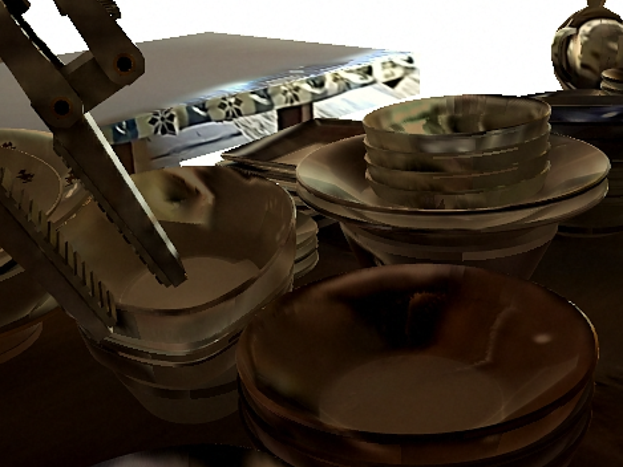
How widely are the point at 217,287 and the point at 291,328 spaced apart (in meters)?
0.090

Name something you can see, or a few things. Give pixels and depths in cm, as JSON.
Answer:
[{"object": "brown bowl", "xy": [304, 364], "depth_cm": 35.6}]

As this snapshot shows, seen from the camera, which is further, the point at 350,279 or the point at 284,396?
the point at 350,279

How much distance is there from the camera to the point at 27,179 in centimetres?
52.0

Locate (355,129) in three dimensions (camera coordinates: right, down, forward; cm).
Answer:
(3.6, -8.6, 72.8)

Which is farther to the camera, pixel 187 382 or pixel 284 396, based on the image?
pixel 187 382

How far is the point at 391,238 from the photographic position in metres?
0.507

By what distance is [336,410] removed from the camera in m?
0.332

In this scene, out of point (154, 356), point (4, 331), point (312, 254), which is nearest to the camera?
point (154, 356)

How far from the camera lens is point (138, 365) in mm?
383

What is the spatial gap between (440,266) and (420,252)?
112 millimetres

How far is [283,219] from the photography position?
0.470 m

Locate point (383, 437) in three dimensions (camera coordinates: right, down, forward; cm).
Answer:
(2.2, 6.3, 27.1)

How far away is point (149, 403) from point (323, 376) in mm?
112

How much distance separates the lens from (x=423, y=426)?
0.318 m

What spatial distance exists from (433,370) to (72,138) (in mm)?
179

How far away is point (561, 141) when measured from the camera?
1.920ft

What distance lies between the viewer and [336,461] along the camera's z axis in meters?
0.280
